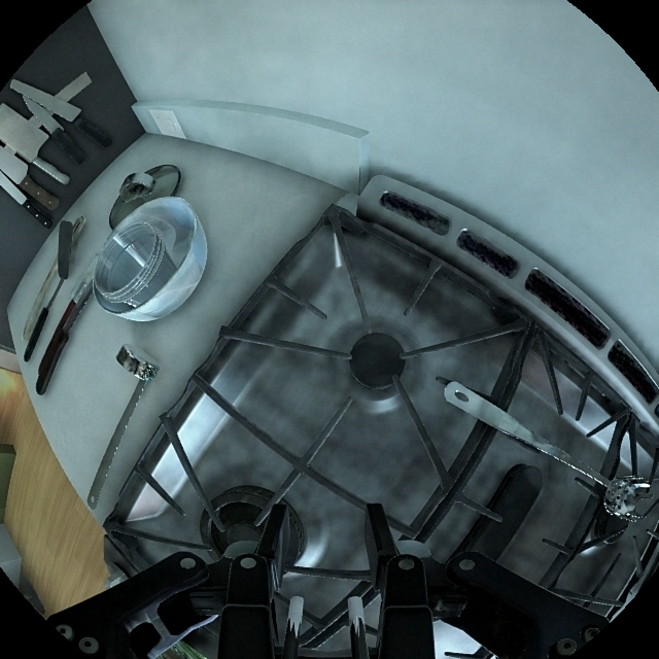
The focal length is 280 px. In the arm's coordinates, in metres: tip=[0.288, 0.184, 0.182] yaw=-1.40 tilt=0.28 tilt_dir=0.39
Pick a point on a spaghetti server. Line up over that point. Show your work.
Spaghetti server: pixel (527, 436)
Where the gripper would land: (339, 458)
Error right in the image ≈ 0.183 m
Error up in the image ≈ 0.017 m
Image right, in the arm's axes = (cos(yaw), sin(yaw)) = (cos(-1.40), sin(-1.40)) = (0.170, -0.985)
Image up, in the arm's axes = (-sin(yaw), cos(yaw)) = (0.985, 0.170)
Move = error right · image right + error up · image up = 0.183 · (0.170, -0.985) + 0.017 · (0.985, 0.170) = (0.048, -0.177) m
New position = tip + move = (0.288, 0.184) + (0.048, -0.177) = (0.336, 0.007) m
Length of the move = √(0.048² + (-0.177)²) = 0.183 m
Lined up before moving (within 0.02 m)? 0.183 ≥ 0.02, so no
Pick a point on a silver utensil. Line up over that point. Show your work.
Silver utensil: pixel (141, 366)
Where the gripper would land: (339, 458)
Error right in the image ≈ -0.218 m
Error up in the image ≈ 0.091 m
Image right, in the arm's axes = (cos(yaw), sin(yaw)) = (cos(-1.40), sin(-1.40)) = (0.170, -0.985)
Image up, in the arm's axes = (-sin(yaw), cos(yaw)) = (0.985, 0.170)
Move = error right · image right + error up · image up = -0.218 · (0.170, -0.985) + 0.091 · (0.985, 0.170) = (0.053, 0.230) m
New position = tip + move = (0.288, 0.184) + (0.053, 0.230) = (0.341, 0.414) m
Length of the move = √(0.053² + 0.230²) = 0.236 m
Lined up before moving (within 0.02 m)? 0.236 ≥ 0.02, so no
